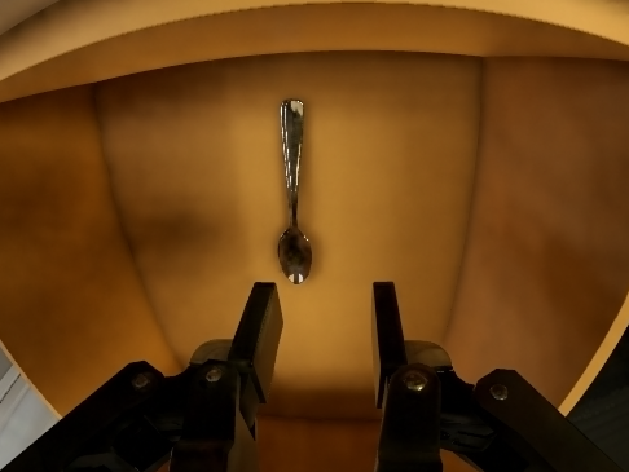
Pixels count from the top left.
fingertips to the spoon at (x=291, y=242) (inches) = 7
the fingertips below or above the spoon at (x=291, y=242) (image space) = below
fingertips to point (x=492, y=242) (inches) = 7
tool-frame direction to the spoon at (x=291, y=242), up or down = down
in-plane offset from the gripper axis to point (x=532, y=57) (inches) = right: 5; up: 4
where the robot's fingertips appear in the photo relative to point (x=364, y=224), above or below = below
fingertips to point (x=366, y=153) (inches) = 7
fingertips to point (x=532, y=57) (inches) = 7
